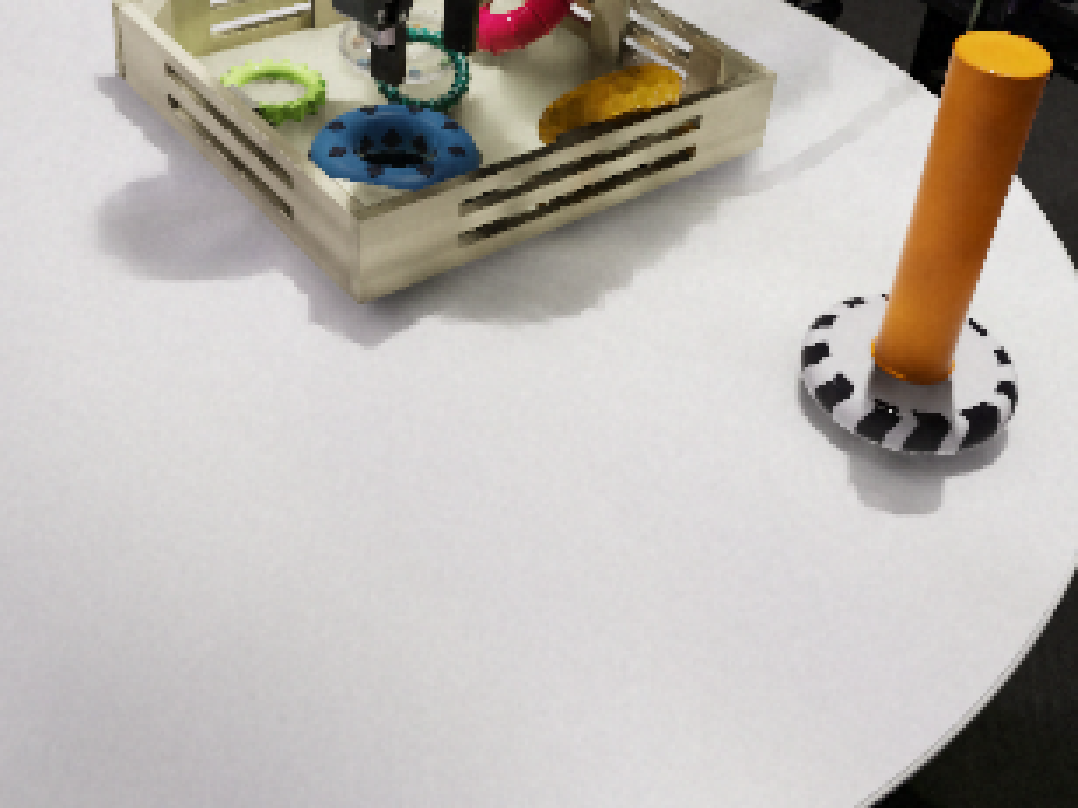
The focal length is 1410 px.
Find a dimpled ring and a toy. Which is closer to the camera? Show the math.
Dimpled ring: pixel (645, 82), depth ≈ 77.6 cm
Toy: pixel (946, 397), depth ≈ 66.1 cm
Comparison: 66.1 < 77.6
Answer: toy
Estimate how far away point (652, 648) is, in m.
0.560
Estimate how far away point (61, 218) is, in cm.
76.3
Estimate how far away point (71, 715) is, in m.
0.515
